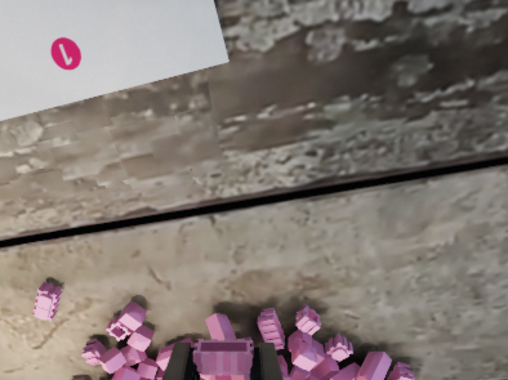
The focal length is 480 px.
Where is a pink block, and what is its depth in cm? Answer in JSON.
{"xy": [271, 326], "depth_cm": 18.1}
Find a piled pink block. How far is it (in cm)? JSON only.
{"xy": [125, 375], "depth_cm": 19.2}
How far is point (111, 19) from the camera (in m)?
0.14
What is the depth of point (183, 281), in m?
0.18
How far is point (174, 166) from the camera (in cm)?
16.1
